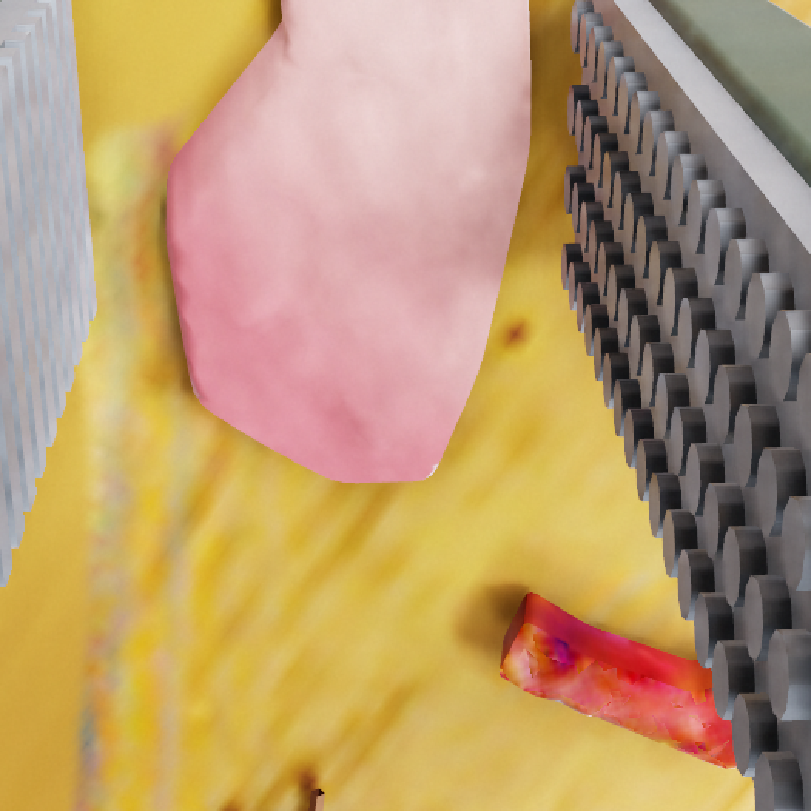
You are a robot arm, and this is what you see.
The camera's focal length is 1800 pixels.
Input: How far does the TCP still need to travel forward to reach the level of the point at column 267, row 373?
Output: about 0.5 cm
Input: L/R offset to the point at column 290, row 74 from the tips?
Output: 0.2 cm to the left
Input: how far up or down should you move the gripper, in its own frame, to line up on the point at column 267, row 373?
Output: 1.7 cm down
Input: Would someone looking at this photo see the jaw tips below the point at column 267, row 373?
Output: no
